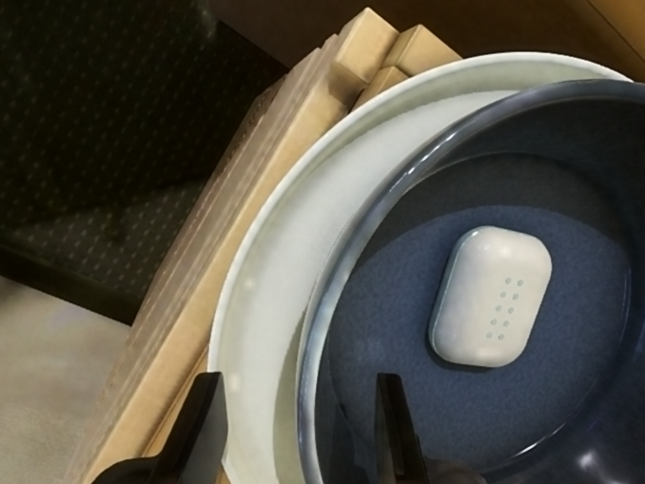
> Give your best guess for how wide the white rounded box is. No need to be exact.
4 cm
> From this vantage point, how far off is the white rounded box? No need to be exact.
17 cm
